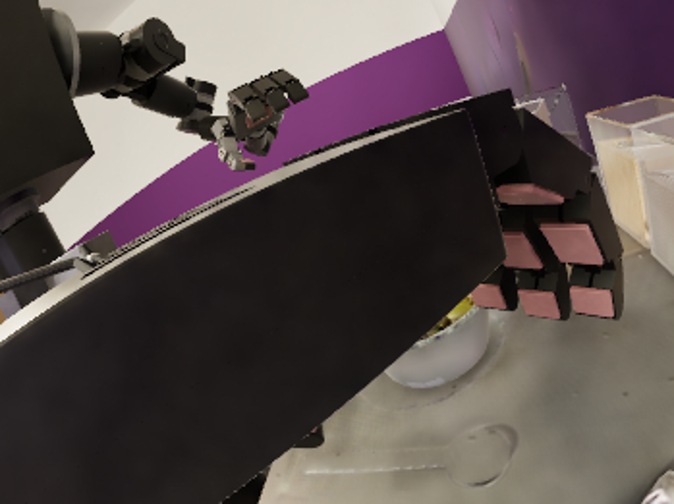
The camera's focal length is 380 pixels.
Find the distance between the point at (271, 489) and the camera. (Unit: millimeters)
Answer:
The camera is 273 millimeters from the point at (271, 489).
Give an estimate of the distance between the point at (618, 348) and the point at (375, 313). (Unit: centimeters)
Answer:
Close to 26.3 centimeters.
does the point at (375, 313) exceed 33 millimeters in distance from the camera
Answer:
yep
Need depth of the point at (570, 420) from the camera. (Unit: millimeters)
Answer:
It's 200 millimeters away.
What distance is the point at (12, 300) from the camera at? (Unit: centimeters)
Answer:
The camera is 10.8 centimeters from the point at (12, 300).
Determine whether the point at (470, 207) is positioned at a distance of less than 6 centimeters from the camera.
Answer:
nope
